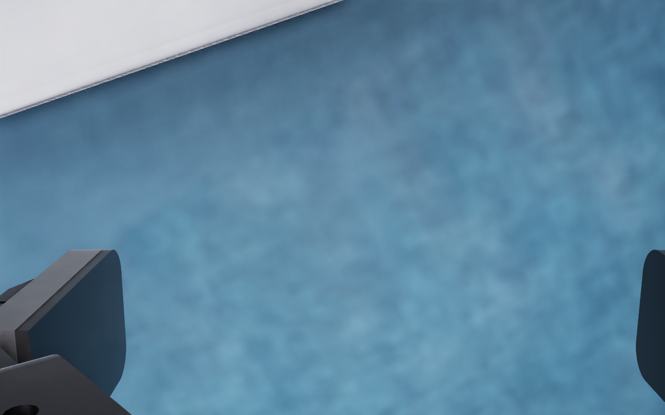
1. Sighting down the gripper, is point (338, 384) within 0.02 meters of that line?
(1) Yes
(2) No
(2)
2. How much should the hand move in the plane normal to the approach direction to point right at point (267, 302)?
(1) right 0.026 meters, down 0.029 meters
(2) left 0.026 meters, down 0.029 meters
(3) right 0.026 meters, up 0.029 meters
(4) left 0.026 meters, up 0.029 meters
(2)
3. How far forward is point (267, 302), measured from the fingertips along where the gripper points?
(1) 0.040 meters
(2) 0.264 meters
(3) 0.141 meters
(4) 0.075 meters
(4)
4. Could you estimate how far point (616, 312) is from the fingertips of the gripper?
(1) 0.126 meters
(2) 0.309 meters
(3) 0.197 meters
(1)
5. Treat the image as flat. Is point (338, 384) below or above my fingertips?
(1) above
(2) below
(2)
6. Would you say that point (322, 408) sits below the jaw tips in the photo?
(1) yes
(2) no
(1)
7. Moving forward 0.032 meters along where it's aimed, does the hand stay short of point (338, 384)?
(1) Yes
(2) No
(1)
